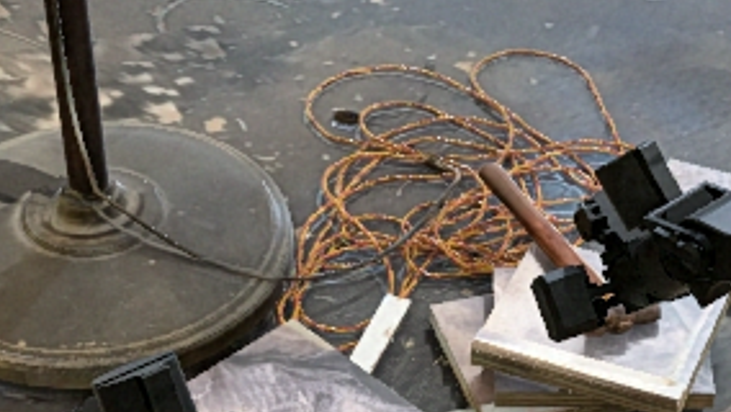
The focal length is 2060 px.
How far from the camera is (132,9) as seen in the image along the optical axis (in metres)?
2.602

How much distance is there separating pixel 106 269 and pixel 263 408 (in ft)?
1.310

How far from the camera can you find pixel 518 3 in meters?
2.604

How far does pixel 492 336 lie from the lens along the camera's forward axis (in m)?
2.000

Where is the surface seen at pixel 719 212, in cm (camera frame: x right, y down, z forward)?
(29.0, 0.5, 168.1)

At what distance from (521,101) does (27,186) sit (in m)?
0.595

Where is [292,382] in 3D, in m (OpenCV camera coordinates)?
(-0.063, 0.152, 1.783)

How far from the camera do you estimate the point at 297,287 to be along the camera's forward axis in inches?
84.59

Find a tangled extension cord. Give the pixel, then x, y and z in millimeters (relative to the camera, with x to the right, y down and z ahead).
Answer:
(338,114), at (-31, -106, 2402)

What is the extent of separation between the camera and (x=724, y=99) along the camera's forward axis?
2.437 meters

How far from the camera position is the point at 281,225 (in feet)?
7.216

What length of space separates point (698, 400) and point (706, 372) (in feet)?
0.106

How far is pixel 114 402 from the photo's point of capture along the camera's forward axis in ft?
4.331

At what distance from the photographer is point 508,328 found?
201.7cm
